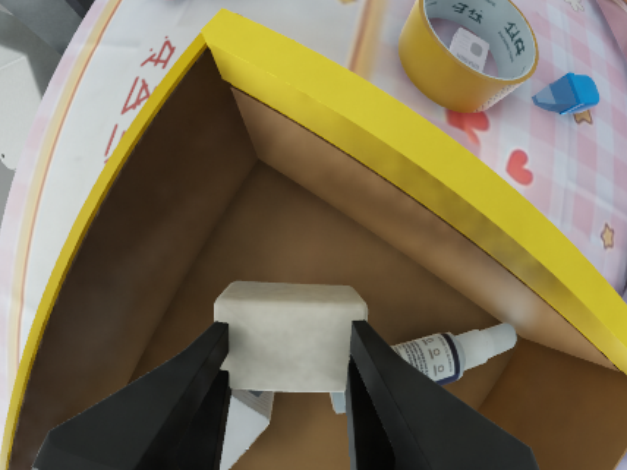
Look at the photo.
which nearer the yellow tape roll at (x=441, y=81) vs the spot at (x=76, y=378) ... The spot at (x=76, y=378)
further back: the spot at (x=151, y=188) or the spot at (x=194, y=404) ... The spot at (x=151, y=188)
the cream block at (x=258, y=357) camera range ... 97 mm
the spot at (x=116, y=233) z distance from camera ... 84 mm
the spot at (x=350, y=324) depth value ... 99 mm
